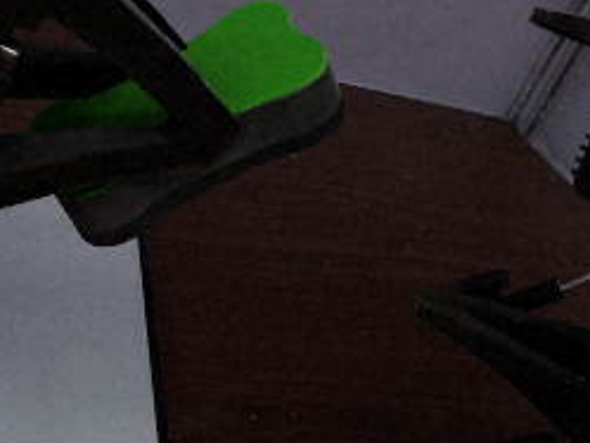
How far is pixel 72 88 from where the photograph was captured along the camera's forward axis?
210 mm

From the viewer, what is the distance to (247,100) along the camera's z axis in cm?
19.8

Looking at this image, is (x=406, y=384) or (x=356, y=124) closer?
(x=406, y=384)

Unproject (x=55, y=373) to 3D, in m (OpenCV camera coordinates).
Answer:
(-0.106, 0.067, 0.392)

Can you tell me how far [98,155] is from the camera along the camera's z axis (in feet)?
0.589

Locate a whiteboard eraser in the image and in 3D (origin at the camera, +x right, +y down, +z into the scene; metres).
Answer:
(247, 41), at (-0.012, -0.044, 0.212)

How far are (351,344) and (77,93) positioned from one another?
0.325 metres

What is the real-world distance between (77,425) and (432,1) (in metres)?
0.640

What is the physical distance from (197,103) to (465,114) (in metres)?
0.767

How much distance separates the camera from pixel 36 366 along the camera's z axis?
39.0 cm

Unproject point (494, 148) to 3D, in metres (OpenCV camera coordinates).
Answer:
(0.194, -0.072, 0.871)

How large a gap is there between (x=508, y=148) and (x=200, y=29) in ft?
1.071

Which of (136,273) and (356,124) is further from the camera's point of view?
(356,124)

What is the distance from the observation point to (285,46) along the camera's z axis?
207mm

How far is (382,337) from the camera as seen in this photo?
1.728 feet

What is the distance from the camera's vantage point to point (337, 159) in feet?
2.315

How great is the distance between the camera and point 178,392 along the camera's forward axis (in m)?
0.421
